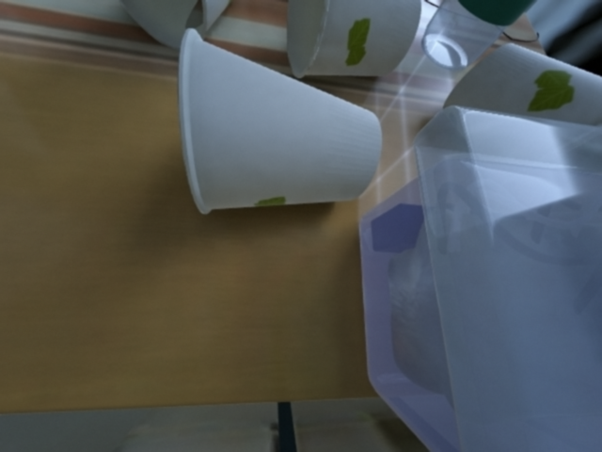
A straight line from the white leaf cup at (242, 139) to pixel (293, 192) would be 0.032 meters long.
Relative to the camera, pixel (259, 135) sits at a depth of 0.065 meters.
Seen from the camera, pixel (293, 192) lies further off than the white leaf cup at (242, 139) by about 0.022 meters.
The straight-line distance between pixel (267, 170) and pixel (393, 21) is 0.152 meters.
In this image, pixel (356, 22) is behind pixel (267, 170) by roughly 0.044 meters.
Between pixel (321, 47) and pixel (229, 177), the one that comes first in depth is pixel (229, 177).
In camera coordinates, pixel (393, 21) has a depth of 0.125 meters.
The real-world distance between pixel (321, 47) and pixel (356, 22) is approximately 0.026 meters.
